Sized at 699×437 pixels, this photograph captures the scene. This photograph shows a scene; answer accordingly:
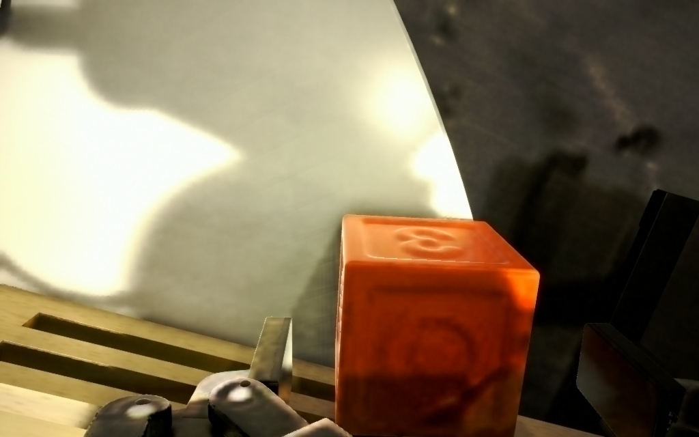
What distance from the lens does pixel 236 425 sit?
94mm

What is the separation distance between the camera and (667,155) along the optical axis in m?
0.91

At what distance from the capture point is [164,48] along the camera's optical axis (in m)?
0.17

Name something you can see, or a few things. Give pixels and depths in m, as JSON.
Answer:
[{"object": "orange block", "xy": [443, 369], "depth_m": 0.146}]

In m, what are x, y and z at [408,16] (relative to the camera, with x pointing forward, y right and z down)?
(0.836, 0.095, -0.326)

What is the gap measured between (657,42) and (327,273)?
0.89 meters

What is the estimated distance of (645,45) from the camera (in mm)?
857

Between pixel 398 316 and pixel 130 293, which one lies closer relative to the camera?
pixel 398 316

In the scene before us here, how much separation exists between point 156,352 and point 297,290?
5.5cm

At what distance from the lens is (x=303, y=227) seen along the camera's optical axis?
19.0cm

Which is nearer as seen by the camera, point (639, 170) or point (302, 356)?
point (302, 356)

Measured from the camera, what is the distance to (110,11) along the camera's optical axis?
16.9 cm

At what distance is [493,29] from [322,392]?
0.79 meters

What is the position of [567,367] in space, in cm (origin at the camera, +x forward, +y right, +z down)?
(100.7, 42.3, 28.9)

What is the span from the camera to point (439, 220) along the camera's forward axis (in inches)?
7.29

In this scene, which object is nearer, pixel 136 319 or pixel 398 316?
pixel 398 316

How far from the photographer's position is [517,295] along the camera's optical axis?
14.0cm

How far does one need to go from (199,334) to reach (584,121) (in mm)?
853
